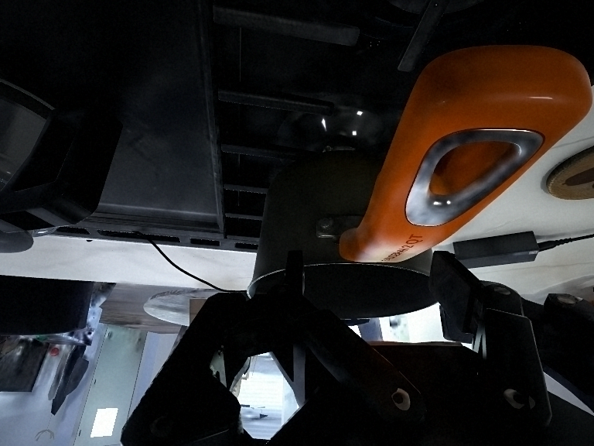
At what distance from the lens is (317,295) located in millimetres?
366

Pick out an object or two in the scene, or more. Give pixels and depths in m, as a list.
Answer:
- black pot (353, 237): 0.140 m
- stove grate (254, 14): 0.185 m
- black power adapter (494, 254): 0.481 m

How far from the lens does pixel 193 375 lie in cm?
8.1

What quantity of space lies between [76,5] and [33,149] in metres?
0.099

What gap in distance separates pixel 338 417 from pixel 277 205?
21.4cm

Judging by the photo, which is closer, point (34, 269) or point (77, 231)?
point (77, 231)

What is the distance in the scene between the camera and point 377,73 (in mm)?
292

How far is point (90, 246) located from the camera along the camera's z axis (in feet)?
1.861

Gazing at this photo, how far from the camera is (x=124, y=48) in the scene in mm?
209

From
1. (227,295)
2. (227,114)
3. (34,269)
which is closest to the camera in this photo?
(227,295)

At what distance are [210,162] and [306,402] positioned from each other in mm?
265

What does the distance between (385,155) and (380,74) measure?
0.108m

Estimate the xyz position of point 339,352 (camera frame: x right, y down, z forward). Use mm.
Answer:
(11, 33, 82)

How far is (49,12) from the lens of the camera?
0.190 metres

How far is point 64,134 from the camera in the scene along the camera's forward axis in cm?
24.2

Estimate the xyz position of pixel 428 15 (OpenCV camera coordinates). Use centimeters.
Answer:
(7.4, -11.7, 18.3)

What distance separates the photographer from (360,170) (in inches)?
10.27

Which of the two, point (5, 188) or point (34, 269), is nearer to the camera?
point (5, 188)
